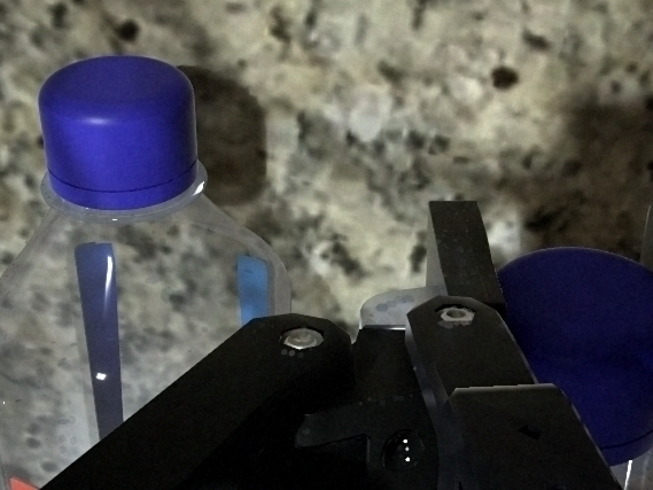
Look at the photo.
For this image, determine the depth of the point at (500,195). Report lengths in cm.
23.8
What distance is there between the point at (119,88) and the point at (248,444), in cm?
10.9
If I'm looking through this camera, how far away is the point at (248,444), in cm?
10.5
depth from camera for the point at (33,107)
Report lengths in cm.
24.2
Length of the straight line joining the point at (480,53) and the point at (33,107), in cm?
10.2
